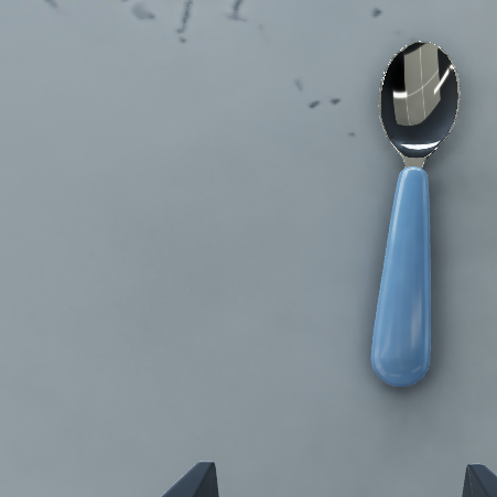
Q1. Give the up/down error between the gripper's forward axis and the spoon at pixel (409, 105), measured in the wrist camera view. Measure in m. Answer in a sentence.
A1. The end-effector-frame vertical offset from the gripper line to the spoon at pixel (409, 105) comes out to 0.039 metres up.

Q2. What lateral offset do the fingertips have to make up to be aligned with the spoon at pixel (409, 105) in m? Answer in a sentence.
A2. Centering the tool tip on the spoon at pixel (409, 105) calls for a sideways translation of 0.028 metres right.

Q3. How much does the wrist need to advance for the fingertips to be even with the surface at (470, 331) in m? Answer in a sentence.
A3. Depth-wise, along the approach, the surface at (470, 331) lies in front of the fingers by 0.104 metres.

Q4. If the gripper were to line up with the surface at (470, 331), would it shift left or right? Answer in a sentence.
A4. The side of the gripper that the surface at (470, 331) is on is the right.

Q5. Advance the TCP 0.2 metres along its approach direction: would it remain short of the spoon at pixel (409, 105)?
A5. nope

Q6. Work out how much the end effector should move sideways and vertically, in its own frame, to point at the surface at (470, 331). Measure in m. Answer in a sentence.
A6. To line the gripper up with the surface at (470, 331) in its own frame, it should move 0.047 metres right and 0.027 metres down.

